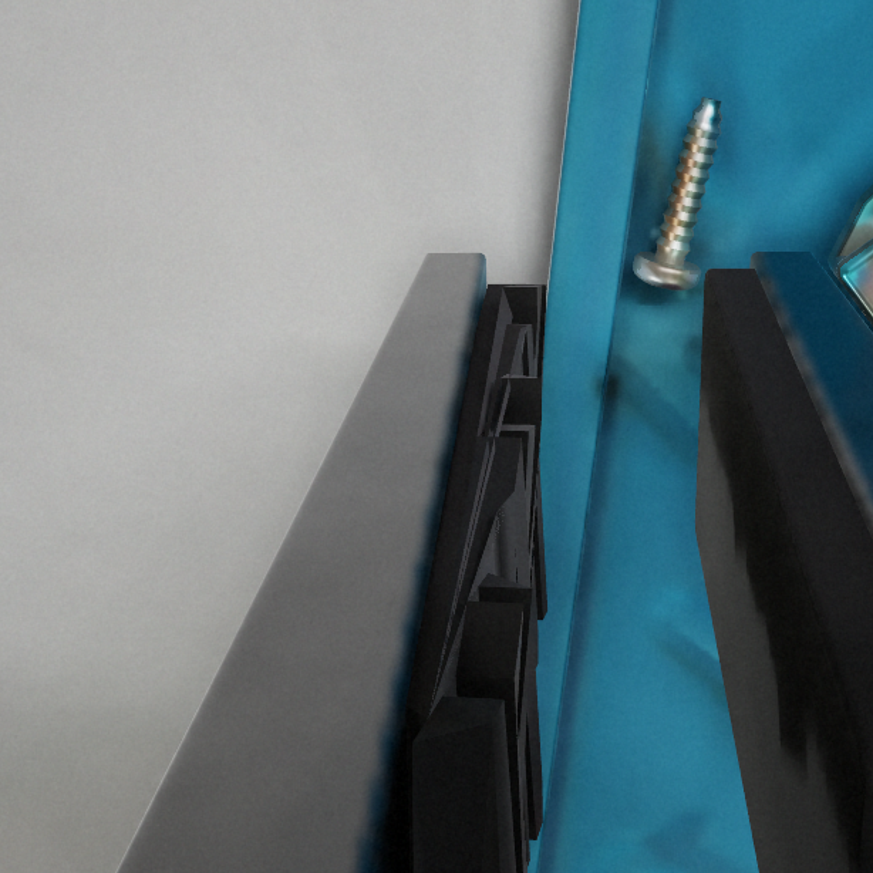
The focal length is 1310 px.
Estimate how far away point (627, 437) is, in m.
0.105
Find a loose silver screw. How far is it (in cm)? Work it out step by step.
Pixel: (676, 233)
Endpoints: (663, 288), (688, 122)
Apparent span = √((688 − 663)² + (288 − 122)²) = 168 px
Real span ≈ 1.2 cm
Distance from the camera = focal length × real span ÷ apparent span = 1310 × 1.2 ÷ 168 = 9.4 cm
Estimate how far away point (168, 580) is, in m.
0.116
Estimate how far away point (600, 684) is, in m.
0.113
